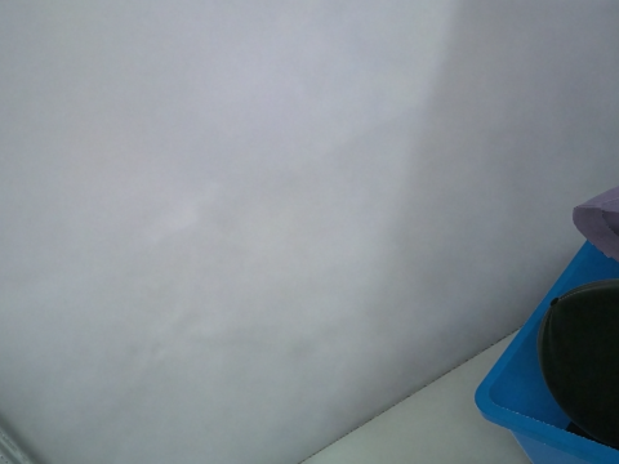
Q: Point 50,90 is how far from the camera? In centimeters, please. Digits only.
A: 57.1
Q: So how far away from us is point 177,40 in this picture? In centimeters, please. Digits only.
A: 59.8
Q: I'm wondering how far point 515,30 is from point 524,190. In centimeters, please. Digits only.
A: 25.2
